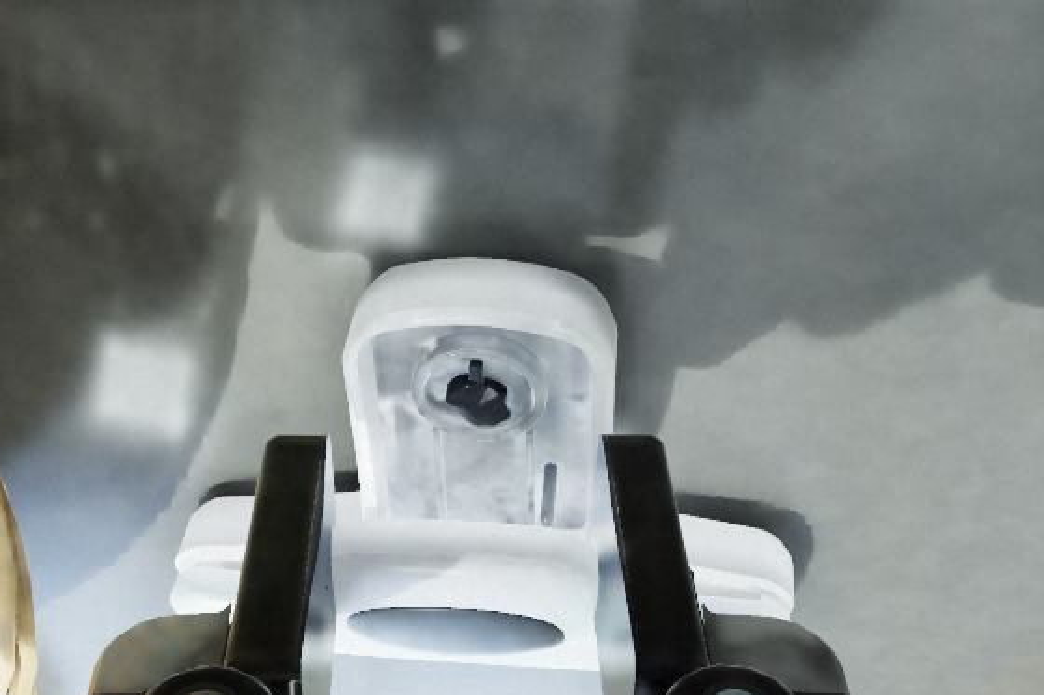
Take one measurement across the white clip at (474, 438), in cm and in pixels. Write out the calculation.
True size: about 4.6 cm
Edges: (462, 661), (485, 259)
Apparent size = sqrt((485 - 462)^2 + (661 - 259)^2) = 403 px
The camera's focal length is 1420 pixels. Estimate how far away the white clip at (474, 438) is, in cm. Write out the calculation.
Distance from the camera = focal length * true size / apparent size = 1420 * 4.6 / 403 = 16.2 cm
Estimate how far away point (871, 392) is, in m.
0.180
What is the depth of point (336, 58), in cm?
15.3
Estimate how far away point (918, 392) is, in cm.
17.9
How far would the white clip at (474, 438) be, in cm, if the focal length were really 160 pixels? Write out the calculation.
Distance from the camera = focal length * true size / apparent size = 160 * 4.6 / 403 = 1.8 cm
